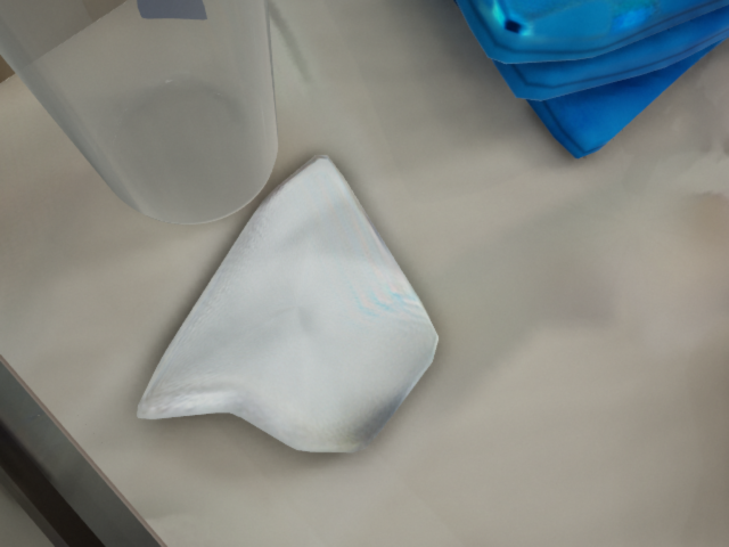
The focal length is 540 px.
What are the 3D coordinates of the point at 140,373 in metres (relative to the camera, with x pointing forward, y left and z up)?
(0.239, 0.099, -0.044)

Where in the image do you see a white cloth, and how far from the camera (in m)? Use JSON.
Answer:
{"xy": [303, 353], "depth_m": 0.220}

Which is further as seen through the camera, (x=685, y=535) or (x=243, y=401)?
(x=685, y=535)

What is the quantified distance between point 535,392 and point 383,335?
8.2 cm

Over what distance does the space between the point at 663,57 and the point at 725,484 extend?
20.5 cm

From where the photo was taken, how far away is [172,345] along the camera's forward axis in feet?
0.751

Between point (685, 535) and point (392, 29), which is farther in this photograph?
point (392, 29)

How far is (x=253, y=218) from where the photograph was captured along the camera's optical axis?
0.253 meters

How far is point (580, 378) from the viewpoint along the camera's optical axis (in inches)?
10.32

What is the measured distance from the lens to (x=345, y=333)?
23.2 centimetres

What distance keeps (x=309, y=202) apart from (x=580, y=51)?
0.434 feet

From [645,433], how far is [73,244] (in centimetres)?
28.3

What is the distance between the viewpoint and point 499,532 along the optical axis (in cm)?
24.0

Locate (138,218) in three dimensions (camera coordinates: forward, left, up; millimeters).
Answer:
(257, 107, 26)

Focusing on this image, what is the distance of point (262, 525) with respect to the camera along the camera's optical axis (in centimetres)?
22.9

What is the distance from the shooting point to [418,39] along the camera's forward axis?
0.301 metres

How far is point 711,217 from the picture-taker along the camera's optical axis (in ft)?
0.964

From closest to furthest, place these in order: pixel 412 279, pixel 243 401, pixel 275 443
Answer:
pixel 243 401, pixel 275 443, pixel 412 279
